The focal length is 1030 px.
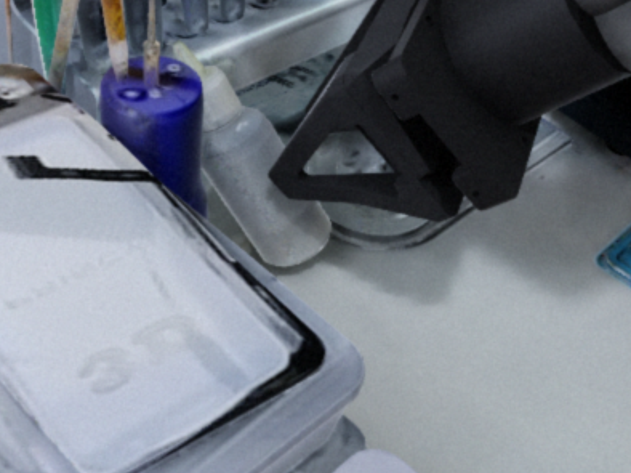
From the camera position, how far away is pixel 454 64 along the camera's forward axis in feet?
1.135

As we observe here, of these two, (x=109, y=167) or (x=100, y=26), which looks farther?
(x=100, y=26)

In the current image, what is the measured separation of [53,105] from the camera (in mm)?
359

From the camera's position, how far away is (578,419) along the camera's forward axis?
425mm

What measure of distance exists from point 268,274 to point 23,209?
0.259 ft

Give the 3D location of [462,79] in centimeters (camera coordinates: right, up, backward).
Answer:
(5.0, 5.3, -34.6)

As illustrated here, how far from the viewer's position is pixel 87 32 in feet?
1.320

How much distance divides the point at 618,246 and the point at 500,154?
0.559ft

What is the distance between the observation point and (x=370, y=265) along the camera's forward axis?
47.6 cm

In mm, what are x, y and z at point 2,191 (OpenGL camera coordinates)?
(-98, 14, -326)

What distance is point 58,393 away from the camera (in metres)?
0.274

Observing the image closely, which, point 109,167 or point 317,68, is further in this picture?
point 317,68

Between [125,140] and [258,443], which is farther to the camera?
[125,140]

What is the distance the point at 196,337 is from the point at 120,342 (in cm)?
2.1

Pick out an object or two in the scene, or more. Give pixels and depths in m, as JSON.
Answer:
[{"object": "white rectangular panel", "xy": [72, 313], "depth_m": 0.294}]

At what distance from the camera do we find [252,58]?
45.1 cm

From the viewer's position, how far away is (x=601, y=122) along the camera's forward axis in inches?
21.11

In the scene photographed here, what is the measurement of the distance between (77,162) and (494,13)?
0.474 ft
